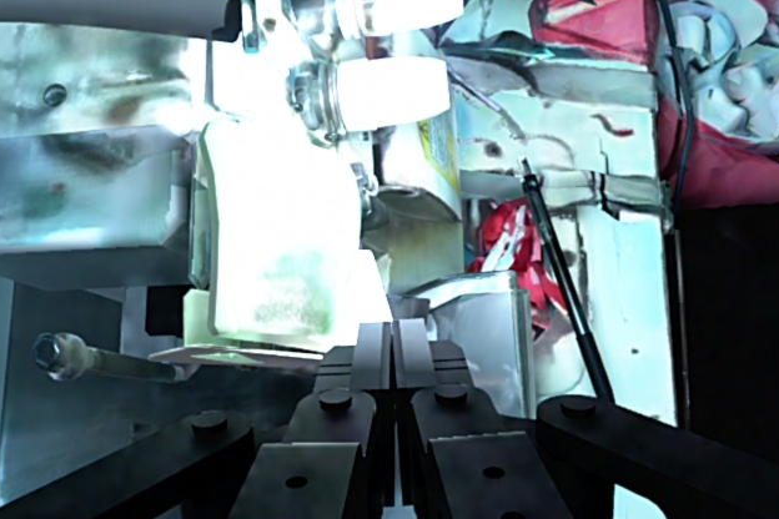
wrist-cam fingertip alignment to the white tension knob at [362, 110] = Left by 0.8 centimeters; up by 4.8 centimeters.
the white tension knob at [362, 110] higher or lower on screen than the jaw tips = Higher.
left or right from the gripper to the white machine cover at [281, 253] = Left.
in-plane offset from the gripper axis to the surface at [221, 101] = Left by 4.7 centimeters; up by 5.1 centimeters.
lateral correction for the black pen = Right by 7.7 centimeters.
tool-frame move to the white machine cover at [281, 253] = Left by 2.7 centimeters; up by 1.6 centimeters; forward by 3.9 centimeters.
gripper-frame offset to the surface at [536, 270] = Right by 7.7 centimeters; down by 4.3 centimeters; forward by 23.5 centimeters.
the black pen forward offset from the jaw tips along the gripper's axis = 24.2 centimeters.
